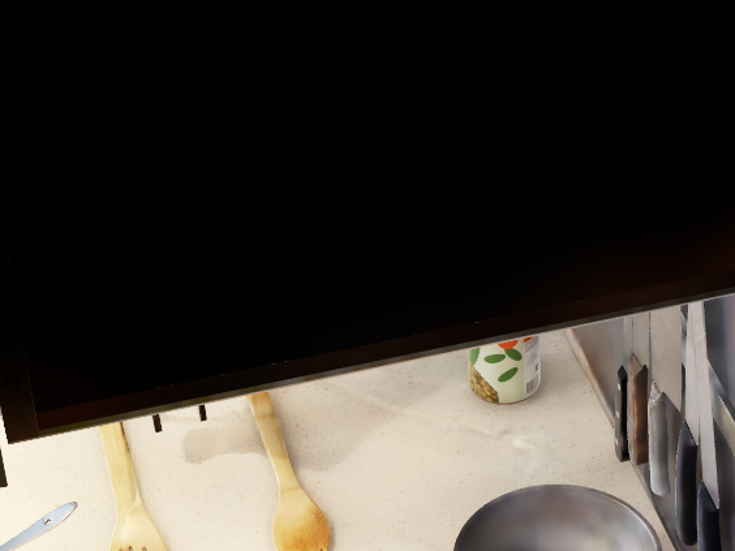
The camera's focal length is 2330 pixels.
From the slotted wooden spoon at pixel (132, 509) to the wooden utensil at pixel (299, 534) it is 0.6 feet.
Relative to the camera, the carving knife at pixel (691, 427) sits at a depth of 6.8 feet.
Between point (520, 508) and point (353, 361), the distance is 2.0 feet.
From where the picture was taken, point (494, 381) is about 7.9 feet away.
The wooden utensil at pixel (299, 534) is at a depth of 7.5 feet.
